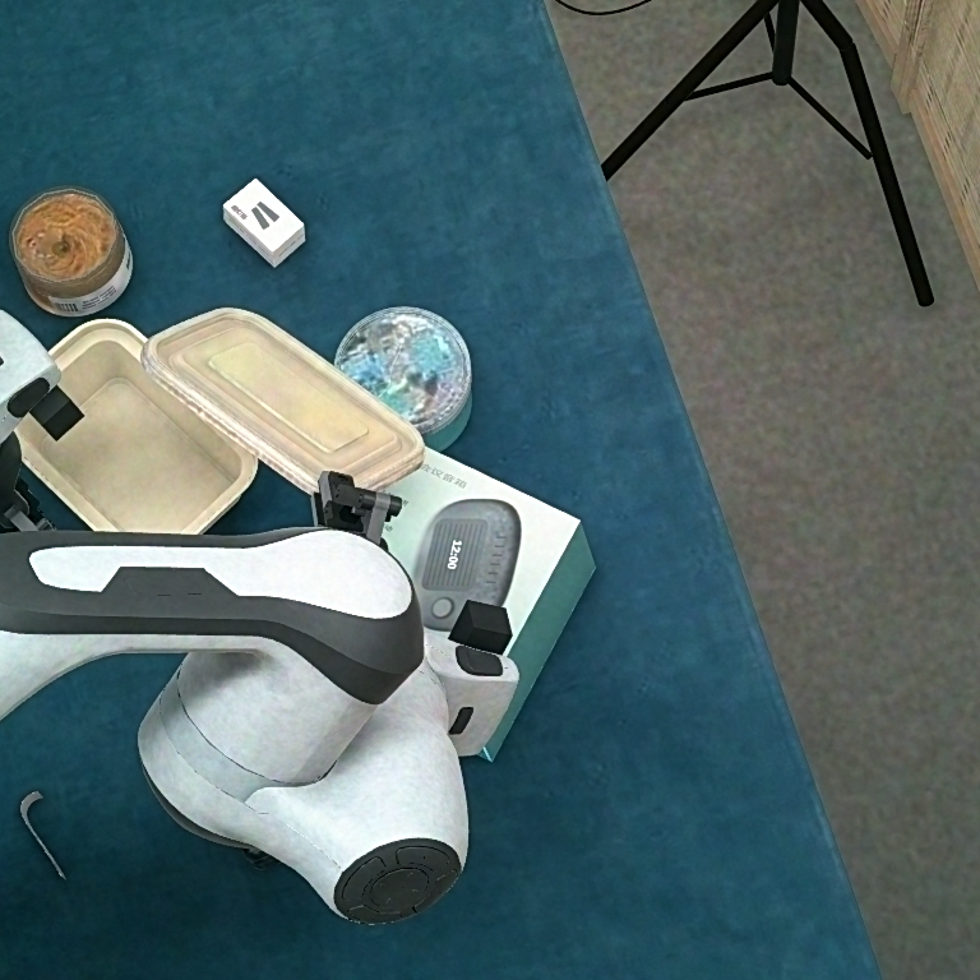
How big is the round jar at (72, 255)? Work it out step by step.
Physical size ~ 9.9 cm
Edges: (45, 190), (96, 311)
Size in pixels = sqrt((96 - 45)**2 + (311 - 190)**2) = 131 px
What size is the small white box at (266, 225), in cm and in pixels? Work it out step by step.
Physical size ~ 6.1 cm
Edges: (235, 195), (293, 250)
Size in pixels = sqrt((293 - 235)**2 + (250 - 195)**2) = 80 px
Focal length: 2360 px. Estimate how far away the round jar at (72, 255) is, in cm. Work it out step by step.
Distance from the camera = focal length * physical size / size in pixels = 2360 * 9.9 / 131 = 178.4 cm
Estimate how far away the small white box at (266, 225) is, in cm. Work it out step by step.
Distance from the camera = focal length * physical size / size in pixels = 2360 * 6.1 / 80 = 179.9 cm
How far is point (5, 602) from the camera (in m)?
1.079
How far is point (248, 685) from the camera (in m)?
1.190
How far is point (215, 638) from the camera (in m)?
1.143
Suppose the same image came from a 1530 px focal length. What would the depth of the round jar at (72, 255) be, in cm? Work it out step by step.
Distance from the camera = focal length * physical size / size in pixels = 1530 * 9.9 / 131 = 115.6 cm
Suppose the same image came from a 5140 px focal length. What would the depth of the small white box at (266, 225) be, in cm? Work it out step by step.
Distance from the camera = focal length * physical size / size in pixels = 5140 * 6.1 / 80 = 391.9 cm
